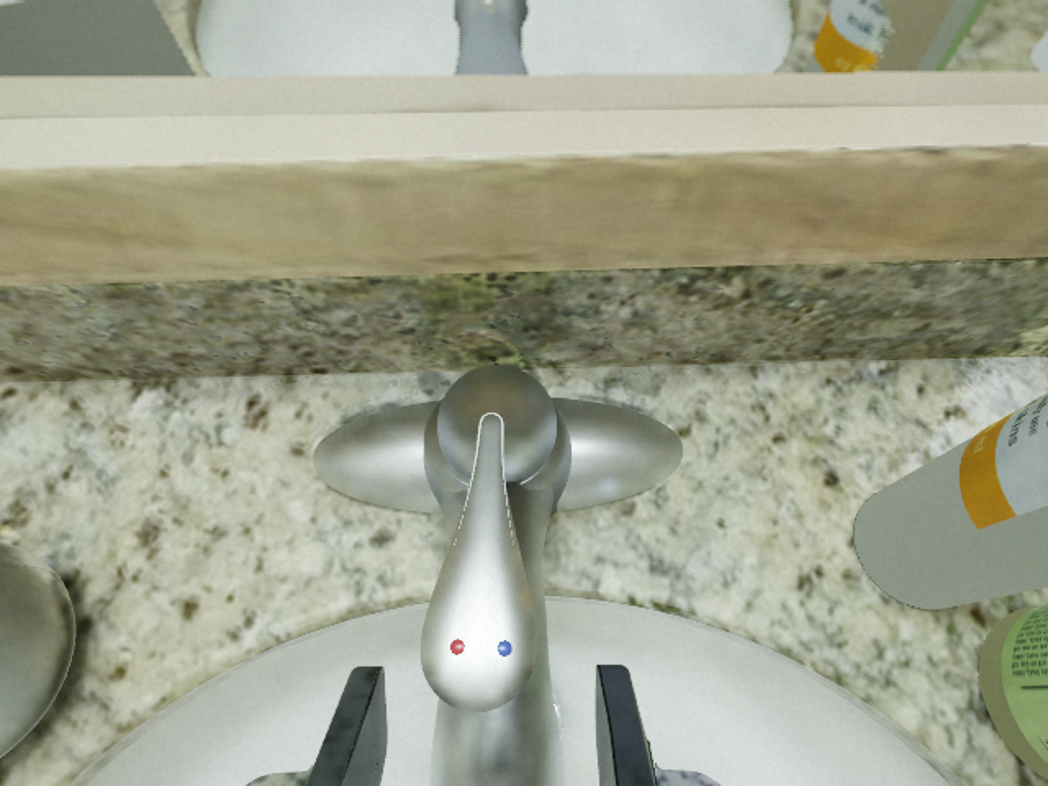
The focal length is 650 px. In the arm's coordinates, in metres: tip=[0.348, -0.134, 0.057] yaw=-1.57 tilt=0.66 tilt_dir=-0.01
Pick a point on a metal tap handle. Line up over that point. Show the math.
Metal tap handle: pixel (472, 619)
Spot straight below the gripper: (493, 698)
Offset right in the picture ≈ -0.005 m
Offset up in the picture ≈ 0.016 m
Picture right, in the arm's axes = (cos(yaw), sin(yaw)) = (cos(-1.57), sin(-1.57)) = (0.001, -1.000)
Picture up, in the arm's axes = (-sin(yaw), cos(yaw)) = (1.000, 0.001)
Move = offset right · picture right + offset up · picture up = -0.005 · (0.001, -1.000) + 0.016 · (1.000, 0.001) = (0.016, 0.005) m
Target = tip + move = (0.348, -0.134) + (0.016, 0.005) = (0.364, -0.129) m
Distance to move = √(0.016² + 0.005²) = 0.017 m
Already lined up (within 0.02 m)? 0.017 < 0.02, so yes
